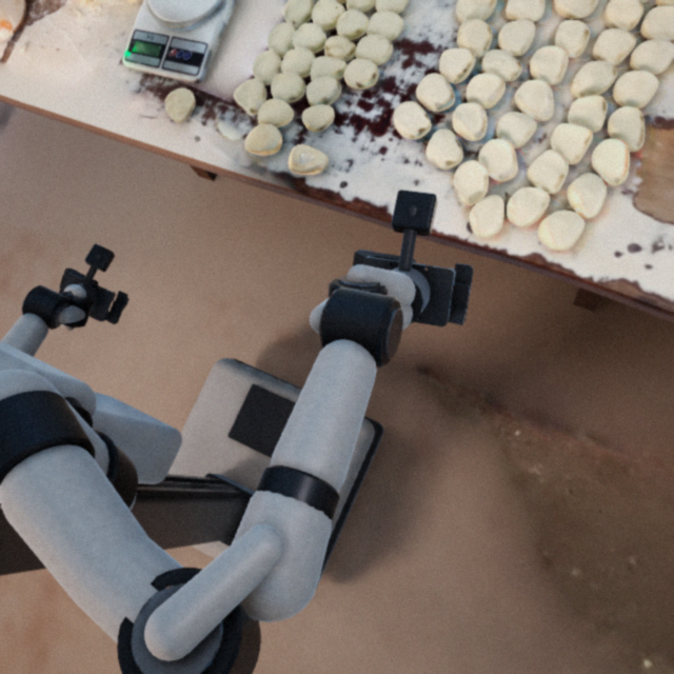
What's the depth to the spot at <312, 199>?
~1.00 meters.
What's the depth to the spot at <627, 513>?
~1.63 meters.
What's the depth to the spot at <211, 549>?
~1.63 meters.
What's the depth to the spot at <627, 429>?
~1.68 meters.
